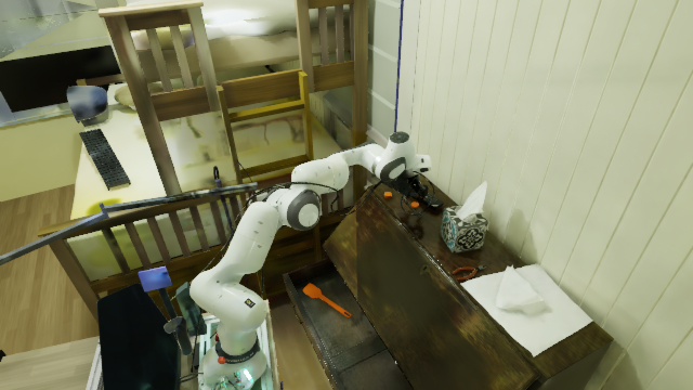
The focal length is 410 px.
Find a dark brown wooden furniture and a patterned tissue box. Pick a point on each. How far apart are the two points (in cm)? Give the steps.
Dark brown wooden furniture: at (468, 354), depth ~ 126.5 cm
Patterned tissue box: at (463, 225), depth ~ 141.7 cm
Offset across the image ~ 38.5 cm
Depth offset = 141.7 - 126.5 = 15.2 cm
Total distance = sqrt(offset across the image**2 + depth offset**2) = sqrt(38.5**2 + 15.2**2) = 41.4 cm
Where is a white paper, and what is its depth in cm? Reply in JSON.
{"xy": [554, 320], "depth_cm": 125.4}
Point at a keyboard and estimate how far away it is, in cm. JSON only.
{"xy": [110, 173], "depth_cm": 229.7}
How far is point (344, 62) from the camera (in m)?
1.99
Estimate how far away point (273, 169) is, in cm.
205.6
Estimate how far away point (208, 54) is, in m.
1.72
